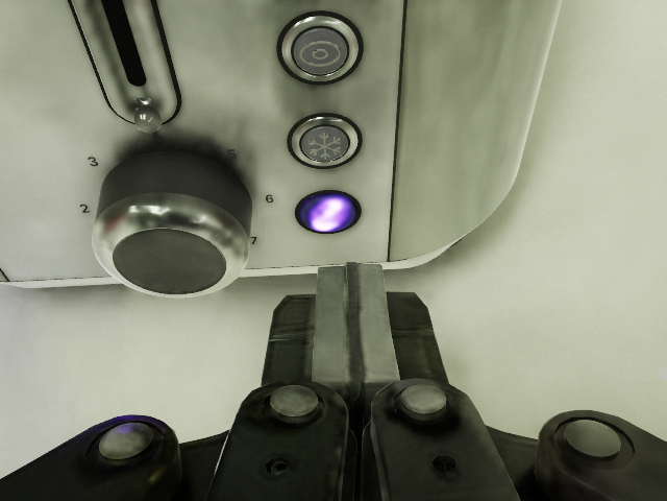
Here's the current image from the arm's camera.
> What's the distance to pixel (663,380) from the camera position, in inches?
Its depth is about 5.9 inches.
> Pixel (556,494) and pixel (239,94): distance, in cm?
7.1 centimeters
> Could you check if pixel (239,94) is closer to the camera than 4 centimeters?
No.
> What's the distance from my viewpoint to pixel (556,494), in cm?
It's 6.7 centimeters away.
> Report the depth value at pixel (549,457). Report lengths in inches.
It's 2.7 inches away.
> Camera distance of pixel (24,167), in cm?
Its depth is about 11.2 centimeters.
